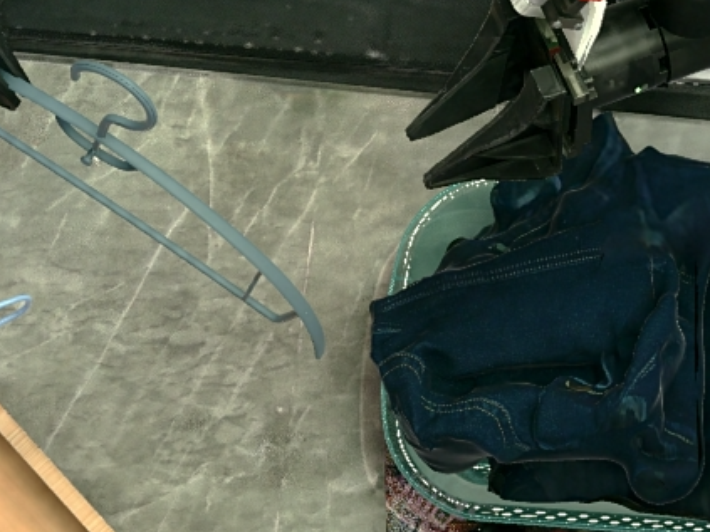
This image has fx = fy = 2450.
Need depth of the blue-grey hanger at (272, 269) from the camera. Report lengths in centimeters.
156 centimeters
So how far away from us is the dark blue denim garment at (616, 354) in this picture, in centimeters?
170 centimeters
Find the real distance, not the image one, between the blue-grey hanger at (272, 269) and pixel (689, 386). Report lengths in centimeters.
33 centimeters
